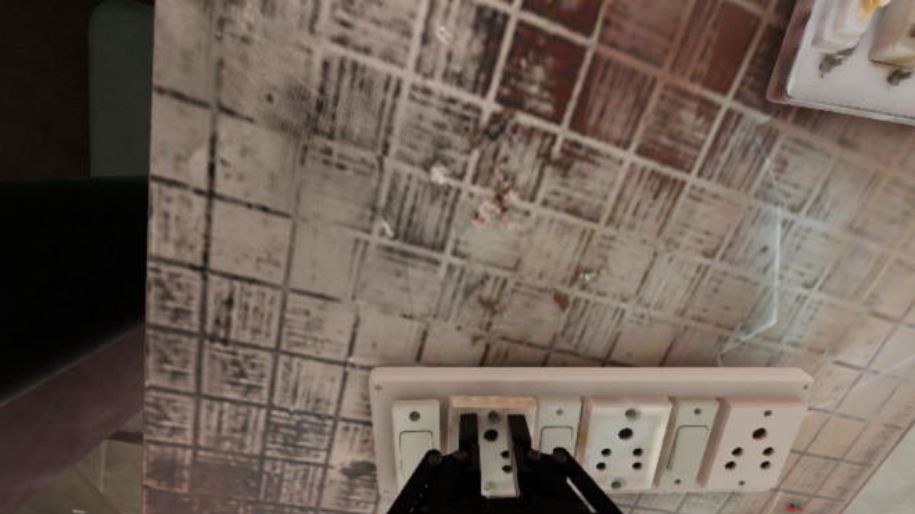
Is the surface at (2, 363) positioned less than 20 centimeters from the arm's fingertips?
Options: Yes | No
No

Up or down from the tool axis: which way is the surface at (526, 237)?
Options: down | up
up

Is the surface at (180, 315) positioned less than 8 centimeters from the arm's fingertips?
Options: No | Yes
No

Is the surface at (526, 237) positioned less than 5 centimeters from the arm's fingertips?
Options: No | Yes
No

